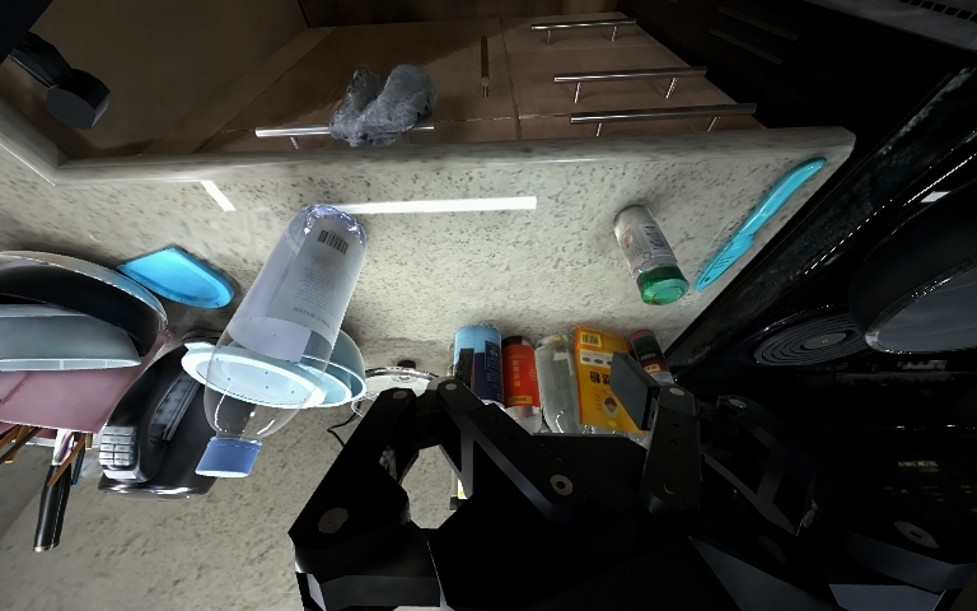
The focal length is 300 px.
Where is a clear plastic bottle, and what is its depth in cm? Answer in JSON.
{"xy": [279, 312], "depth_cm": 23.4}
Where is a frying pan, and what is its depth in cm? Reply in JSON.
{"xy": [893, 261], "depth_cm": 27.8}
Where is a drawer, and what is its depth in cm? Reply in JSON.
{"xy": [520, 41], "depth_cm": 63.1}
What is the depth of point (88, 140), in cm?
33.6
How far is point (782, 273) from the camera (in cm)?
36.2
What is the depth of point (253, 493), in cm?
64.8
